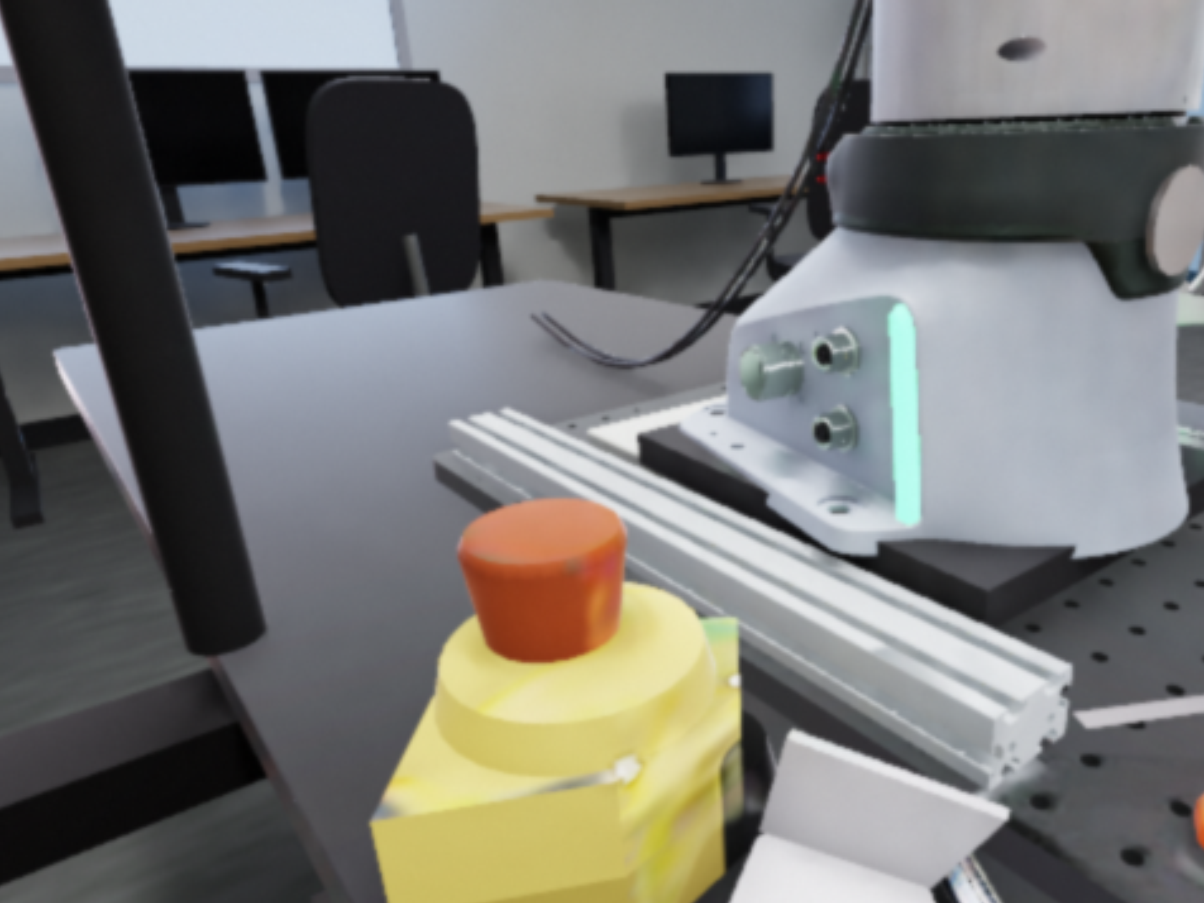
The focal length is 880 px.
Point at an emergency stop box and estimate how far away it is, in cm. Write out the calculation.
Position in the image: (653, 787)
Endpoints: (397, 769), (738, 694)
Size in the image = √((738 - 397)² + (769 - 694)²) = 349 px
Physical size ≈ 8.1 cm
Depth = focal length · physical size / size in the image = 880 · 8.1 / 349 = 20.4 cm
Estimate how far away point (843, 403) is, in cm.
33.3
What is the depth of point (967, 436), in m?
0.295
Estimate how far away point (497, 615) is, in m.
0.202
